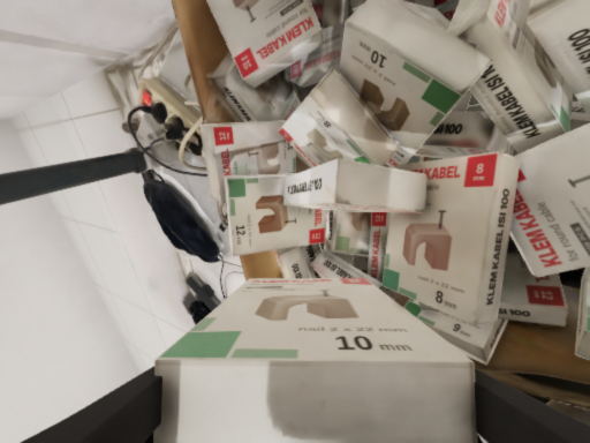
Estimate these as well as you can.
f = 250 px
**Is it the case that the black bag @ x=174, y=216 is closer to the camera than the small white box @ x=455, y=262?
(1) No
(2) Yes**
1

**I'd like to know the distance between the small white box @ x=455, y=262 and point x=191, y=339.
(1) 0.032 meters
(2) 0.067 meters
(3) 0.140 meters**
3

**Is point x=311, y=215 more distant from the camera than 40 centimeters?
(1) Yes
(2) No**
2

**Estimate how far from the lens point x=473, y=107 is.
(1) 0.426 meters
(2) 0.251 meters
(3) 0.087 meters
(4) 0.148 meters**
2

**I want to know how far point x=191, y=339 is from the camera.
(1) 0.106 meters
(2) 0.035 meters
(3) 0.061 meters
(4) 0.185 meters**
3

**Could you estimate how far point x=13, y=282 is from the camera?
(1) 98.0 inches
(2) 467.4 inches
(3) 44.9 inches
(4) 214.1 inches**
3

